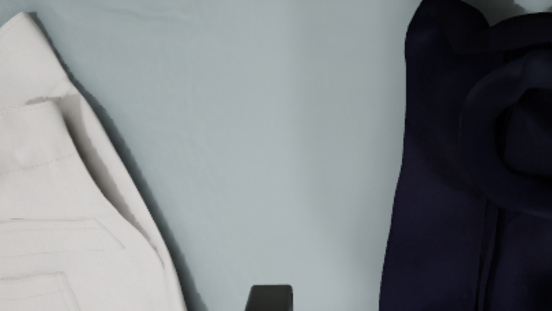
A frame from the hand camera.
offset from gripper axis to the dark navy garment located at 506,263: right: 29 mm, down: 62 mm
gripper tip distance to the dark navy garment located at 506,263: 188 mm
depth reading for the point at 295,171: 436 mm
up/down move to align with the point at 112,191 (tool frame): down: 70 mm
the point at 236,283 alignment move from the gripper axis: left: 101 mm, down: 111 mm
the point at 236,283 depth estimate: 466 mm
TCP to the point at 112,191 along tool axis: 313 mm
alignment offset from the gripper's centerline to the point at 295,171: left: 66 mm, down: 46 mm
